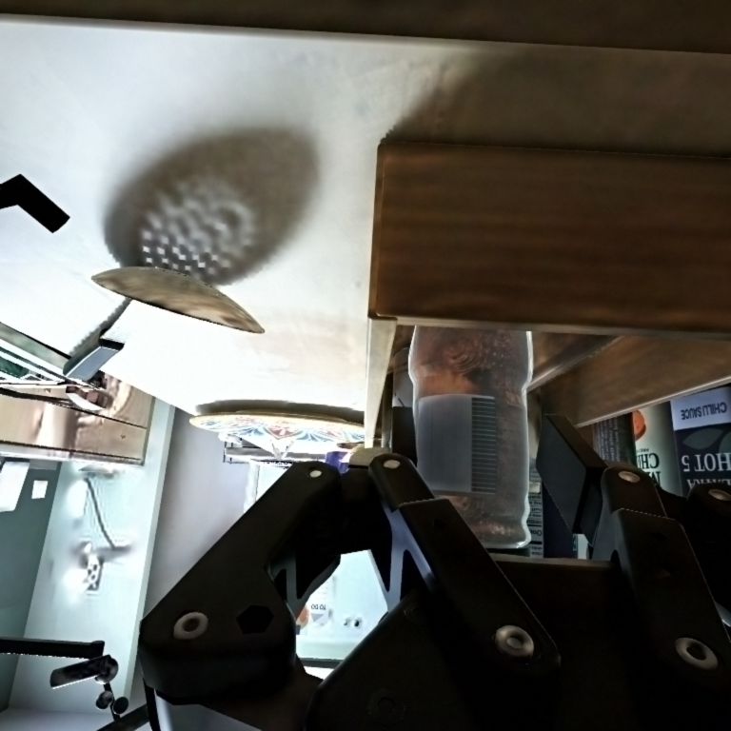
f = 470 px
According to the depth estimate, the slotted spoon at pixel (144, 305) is 24.8cm from the camera.
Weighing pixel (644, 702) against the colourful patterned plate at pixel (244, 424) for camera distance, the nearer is pixel (644, 702).
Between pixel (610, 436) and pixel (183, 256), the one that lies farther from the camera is pixel (610, 436).
